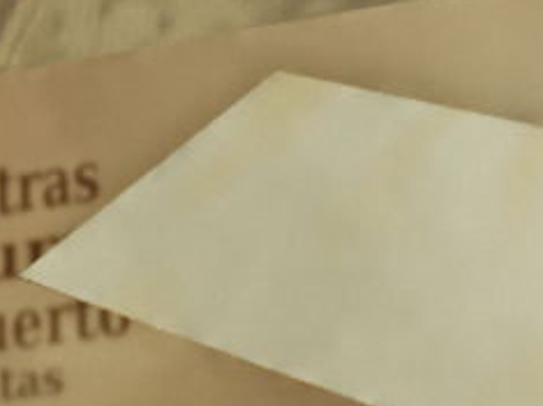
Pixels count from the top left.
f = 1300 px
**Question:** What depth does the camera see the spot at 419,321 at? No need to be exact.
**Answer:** 9 inches

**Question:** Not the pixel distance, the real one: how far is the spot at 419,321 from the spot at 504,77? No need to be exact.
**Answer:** 2 inches

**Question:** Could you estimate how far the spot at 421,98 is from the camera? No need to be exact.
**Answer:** 9 inches

